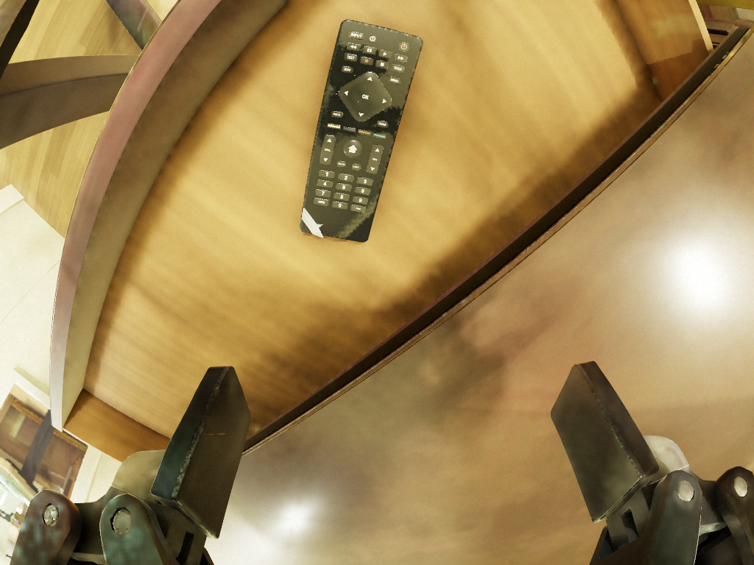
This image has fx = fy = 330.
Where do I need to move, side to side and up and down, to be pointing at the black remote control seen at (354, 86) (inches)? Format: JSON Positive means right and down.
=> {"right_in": -1, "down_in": -3}
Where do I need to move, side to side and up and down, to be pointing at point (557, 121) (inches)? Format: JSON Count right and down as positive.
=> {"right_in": 6, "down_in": -3}
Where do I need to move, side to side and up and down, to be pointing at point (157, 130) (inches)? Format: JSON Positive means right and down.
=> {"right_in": -6, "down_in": -3}
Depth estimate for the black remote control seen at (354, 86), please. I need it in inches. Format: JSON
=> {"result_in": 7}
